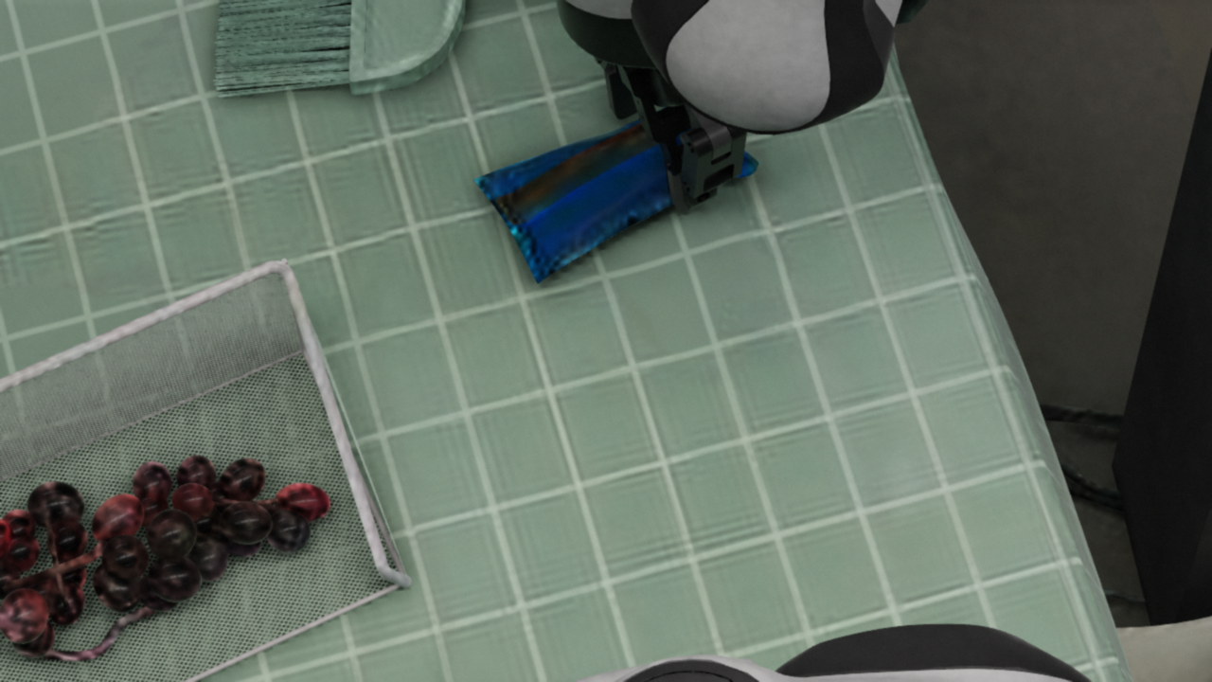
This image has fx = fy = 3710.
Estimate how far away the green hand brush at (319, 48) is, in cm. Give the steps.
Actual size ≈ 11.1 cm
Opposite edges: (215, 48), (451, 48)
Size in the image = 451 - 215 = 236 px
Depth = focal length · actual size / size in the image = 3710 · 11.1 / 236 = 174.5 cm
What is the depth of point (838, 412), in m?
1.665
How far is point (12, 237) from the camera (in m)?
1.714
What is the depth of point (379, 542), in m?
1.612
